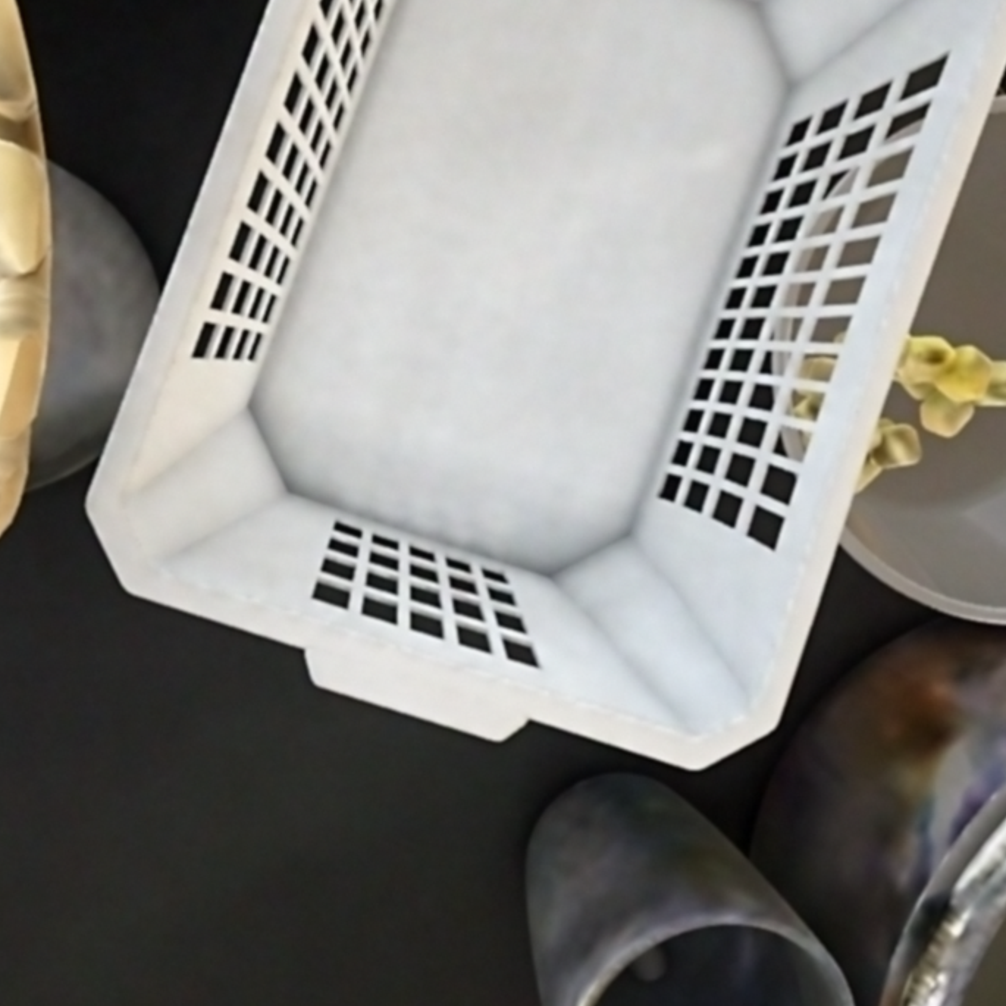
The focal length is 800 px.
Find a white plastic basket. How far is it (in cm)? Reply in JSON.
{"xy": [544, 223], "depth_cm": 31.4}
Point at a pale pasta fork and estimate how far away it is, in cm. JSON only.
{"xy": [6, 329], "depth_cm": 5.8}
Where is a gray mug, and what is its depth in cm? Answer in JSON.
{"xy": [661, 953], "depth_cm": 31.1}
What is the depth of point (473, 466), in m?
0.31
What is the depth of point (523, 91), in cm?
31.2
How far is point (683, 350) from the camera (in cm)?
32.1
